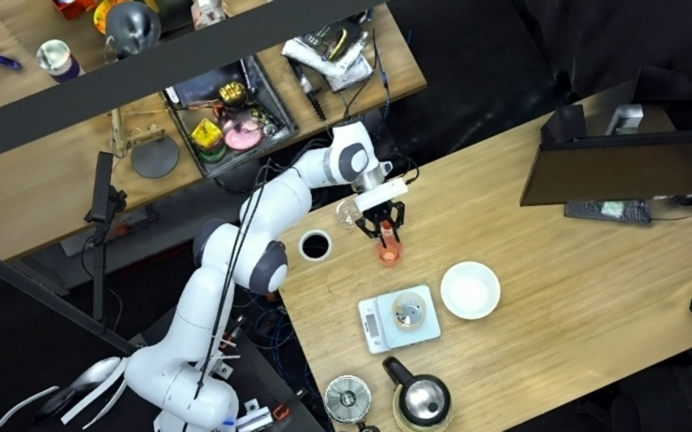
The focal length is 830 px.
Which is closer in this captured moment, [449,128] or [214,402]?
[214,402]

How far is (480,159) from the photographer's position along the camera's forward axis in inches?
94.13

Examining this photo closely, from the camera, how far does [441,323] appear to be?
2244 mm

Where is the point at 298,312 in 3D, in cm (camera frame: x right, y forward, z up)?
(-13.0, 227.7, -26.5)

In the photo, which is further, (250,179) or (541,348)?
(250,179)

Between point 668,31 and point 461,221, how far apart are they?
824 mm

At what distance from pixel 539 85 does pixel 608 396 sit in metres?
1.219

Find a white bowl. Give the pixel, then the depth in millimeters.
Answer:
(468, 291), 2264 millimeters

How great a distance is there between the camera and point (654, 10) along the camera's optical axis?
2432 millimetres

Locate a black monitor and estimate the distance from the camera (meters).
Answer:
(557, 178), 2.043 meters

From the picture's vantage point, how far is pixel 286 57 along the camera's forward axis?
2.581 m

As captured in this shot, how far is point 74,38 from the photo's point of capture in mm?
2700

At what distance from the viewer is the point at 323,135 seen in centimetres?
318.7

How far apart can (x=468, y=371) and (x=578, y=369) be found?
287mm

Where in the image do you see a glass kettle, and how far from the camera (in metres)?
(431,410), 1.945 metres

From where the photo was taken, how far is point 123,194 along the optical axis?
6.640 ft

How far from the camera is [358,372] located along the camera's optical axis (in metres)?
2.215

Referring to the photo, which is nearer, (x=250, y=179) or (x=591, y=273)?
(x=591, y=273)

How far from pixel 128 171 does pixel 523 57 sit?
5.449 ft

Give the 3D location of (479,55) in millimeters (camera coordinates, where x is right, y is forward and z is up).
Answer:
(537, 3336, 645)
